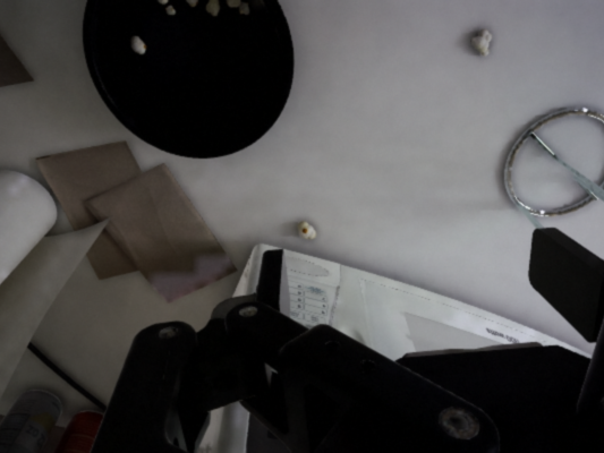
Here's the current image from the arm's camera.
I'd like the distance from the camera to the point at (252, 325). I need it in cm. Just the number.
10.5
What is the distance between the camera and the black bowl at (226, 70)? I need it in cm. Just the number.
44.8
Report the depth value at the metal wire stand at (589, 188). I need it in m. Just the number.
0.470
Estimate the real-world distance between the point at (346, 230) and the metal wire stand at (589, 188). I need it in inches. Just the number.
10.5
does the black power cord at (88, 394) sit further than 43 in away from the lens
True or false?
false
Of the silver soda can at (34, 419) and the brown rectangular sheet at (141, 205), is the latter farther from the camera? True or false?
false
